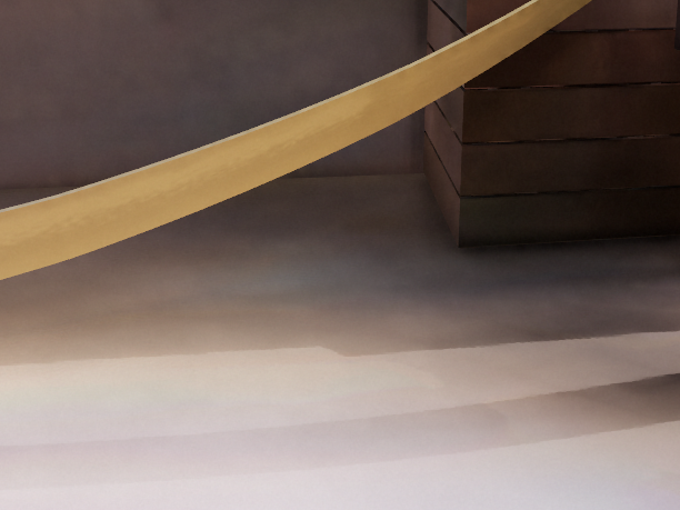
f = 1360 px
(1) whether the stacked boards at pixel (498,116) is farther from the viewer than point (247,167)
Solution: Yes.
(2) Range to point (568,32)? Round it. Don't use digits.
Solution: Forty-eight centimetres.
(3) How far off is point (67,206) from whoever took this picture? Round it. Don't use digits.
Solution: Thirty-four centimetres.
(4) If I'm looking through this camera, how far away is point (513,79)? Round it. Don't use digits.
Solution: Forty-eight centimetres.
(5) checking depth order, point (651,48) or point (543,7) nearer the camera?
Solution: Point (543,7).
